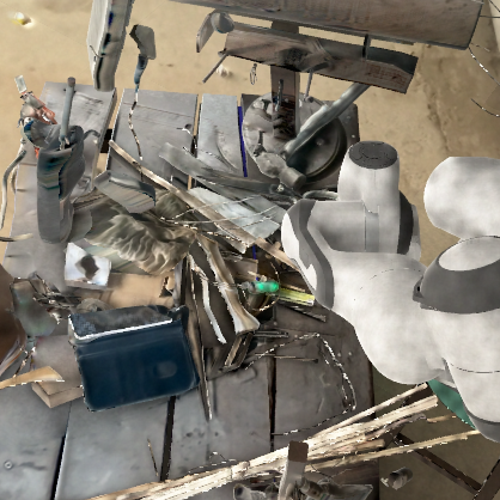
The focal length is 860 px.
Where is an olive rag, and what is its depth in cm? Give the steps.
Location: (125, 231)
Endpoints: (72, 216), (180, 259)
Apparent size = √((180 − 72)² + (259 − 216)²) = 116 px
Real size ≈ 19.9 cm
Distance = focal length × real size ÷ apparent size = 860 × 19.9 ÷ 116 = 147.5 cm
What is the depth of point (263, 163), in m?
1.547
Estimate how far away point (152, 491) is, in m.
1.209
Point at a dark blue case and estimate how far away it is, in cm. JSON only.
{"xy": [138, 360], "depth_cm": 131.1}
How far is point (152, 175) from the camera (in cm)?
156.6
